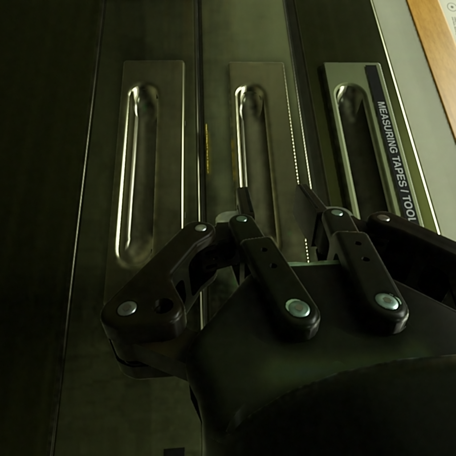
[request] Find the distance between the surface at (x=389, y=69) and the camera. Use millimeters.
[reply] 244 mm
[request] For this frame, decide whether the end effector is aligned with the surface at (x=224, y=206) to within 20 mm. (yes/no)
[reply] No
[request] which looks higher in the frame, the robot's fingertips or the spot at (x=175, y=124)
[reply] The spot at (x=175, y=124)
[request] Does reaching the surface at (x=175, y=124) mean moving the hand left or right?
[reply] Left
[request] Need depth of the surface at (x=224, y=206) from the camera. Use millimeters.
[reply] 199 mm
